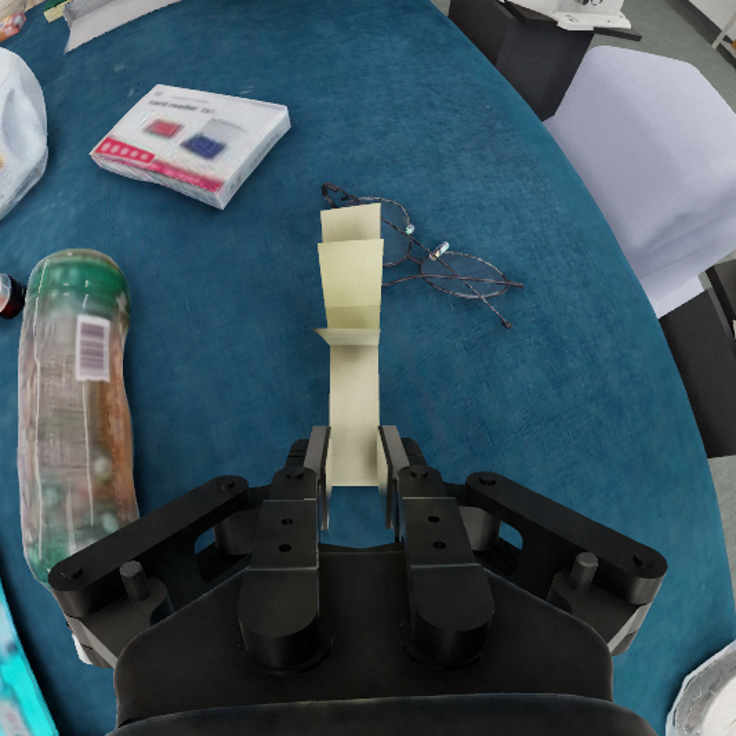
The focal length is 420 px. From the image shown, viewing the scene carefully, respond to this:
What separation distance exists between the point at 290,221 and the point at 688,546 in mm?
342

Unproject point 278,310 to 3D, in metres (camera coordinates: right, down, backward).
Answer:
(-0.052, -0.034, -0.237)

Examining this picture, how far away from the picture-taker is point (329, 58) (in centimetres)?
30.1

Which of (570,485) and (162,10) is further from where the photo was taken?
(162,10)

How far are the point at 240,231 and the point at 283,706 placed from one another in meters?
0.26

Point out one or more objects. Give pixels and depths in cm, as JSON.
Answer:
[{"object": "grey folded board", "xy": [82, 13], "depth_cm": 33.9}, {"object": "eyeglasses", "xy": [475, 271], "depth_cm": 24.2}, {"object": "large white plastic container", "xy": [8, 151], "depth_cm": 20.3}, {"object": "turquoise plastic package", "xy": [15, 717], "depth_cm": 12.5}, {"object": "yellow sticky notes", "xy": [362, 264], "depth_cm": 12.3}]

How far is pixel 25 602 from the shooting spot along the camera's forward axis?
0.18m

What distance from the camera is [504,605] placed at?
0.206ft

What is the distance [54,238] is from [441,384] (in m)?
0.30

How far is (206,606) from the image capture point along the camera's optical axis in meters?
0.06

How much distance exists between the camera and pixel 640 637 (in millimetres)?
191

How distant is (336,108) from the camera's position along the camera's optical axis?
0.925ft

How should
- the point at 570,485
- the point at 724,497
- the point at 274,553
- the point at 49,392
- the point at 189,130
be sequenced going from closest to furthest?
1. the point at 274,553
2. the point at 49,392
3. the point at 570,485
4. the point at 189,130
5. the point at 724,497

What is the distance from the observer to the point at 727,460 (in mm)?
981

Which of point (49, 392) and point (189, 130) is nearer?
point (49, 392)

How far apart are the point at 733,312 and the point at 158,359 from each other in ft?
1.38

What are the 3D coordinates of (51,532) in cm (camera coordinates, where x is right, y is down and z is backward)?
(-14.2, 7.3, -14.1)

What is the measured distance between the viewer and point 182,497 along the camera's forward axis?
0.314 ft
